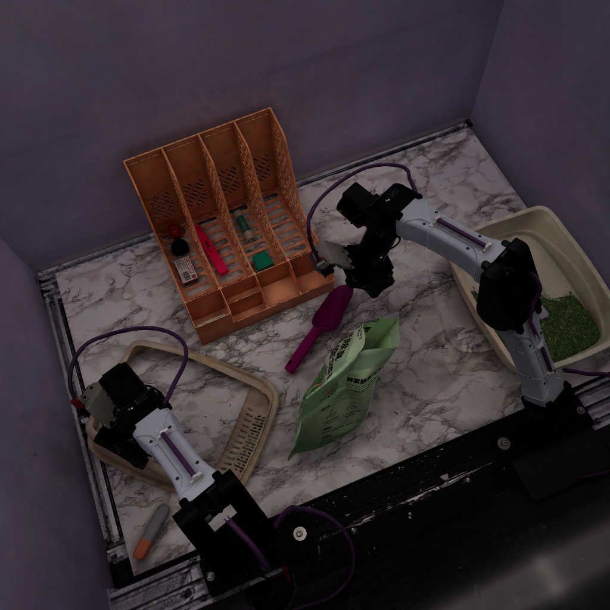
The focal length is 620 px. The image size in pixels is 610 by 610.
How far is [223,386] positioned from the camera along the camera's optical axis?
1325mm

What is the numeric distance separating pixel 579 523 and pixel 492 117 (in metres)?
0.965

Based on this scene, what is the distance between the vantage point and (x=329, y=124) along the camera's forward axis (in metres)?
1.460

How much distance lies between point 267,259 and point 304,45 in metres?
0.464

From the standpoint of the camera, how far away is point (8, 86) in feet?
3.438

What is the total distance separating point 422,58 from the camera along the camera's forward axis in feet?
4.598

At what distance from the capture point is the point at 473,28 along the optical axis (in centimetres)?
138.9

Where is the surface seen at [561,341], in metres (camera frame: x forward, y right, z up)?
(1.332, 0.549, -0.077)

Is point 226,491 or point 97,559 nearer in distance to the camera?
point 226,491

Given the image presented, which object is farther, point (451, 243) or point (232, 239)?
point (232, 239)

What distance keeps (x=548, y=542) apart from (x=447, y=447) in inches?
9.75

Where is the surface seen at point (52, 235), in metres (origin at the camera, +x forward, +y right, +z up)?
(1.403, -0.570, 0.158)

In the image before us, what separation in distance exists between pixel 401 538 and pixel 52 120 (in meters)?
1.012

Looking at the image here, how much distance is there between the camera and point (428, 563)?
115.3 centimetres

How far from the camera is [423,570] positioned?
114.7 cm

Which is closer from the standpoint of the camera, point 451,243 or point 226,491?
point 226,491

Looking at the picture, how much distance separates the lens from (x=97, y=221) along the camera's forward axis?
4.675 ft
